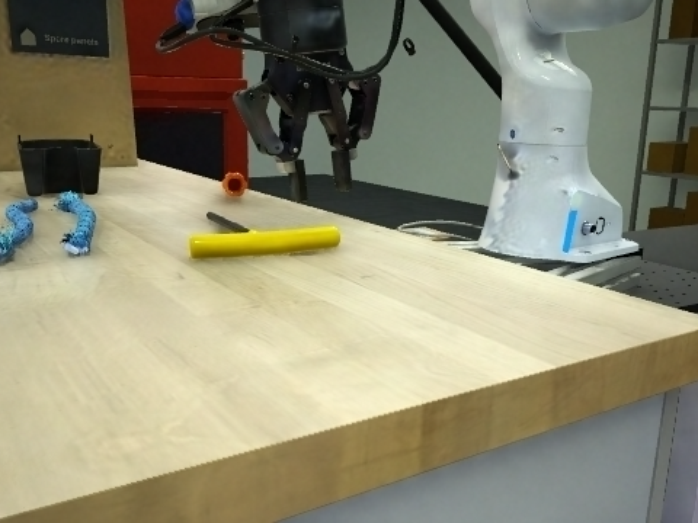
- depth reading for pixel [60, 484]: 239 mm
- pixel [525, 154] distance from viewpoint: 894 mm
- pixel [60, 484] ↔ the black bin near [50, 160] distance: 715 mm
